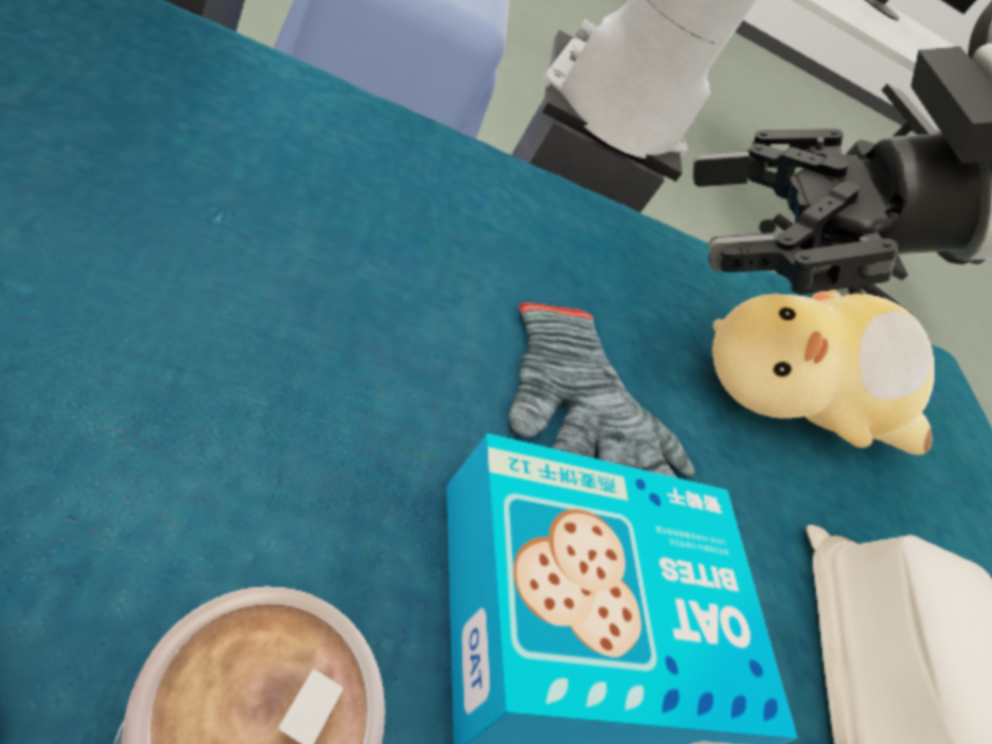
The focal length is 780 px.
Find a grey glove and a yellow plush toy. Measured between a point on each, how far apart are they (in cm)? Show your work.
Grey glove: at (551, 376), depth: about 53.9 cm
Yellow plush toy: at (788, 359), depth: about 58.0 cm
Difference across the image: about 17.6 cm
Depth difference = 58.0 - 53.9 = 4.1 cm
Total distance = sqrt(difference across the image^2 + depth difference^2) = sqrt(17.6^2 + 4.1^2) = 18.1 cm
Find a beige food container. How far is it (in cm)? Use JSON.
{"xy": [839, 728], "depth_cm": 45.4}
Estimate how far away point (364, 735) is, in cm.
28.2
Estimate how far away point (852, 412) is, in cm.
61.2
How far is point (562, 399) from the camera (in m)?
0.536
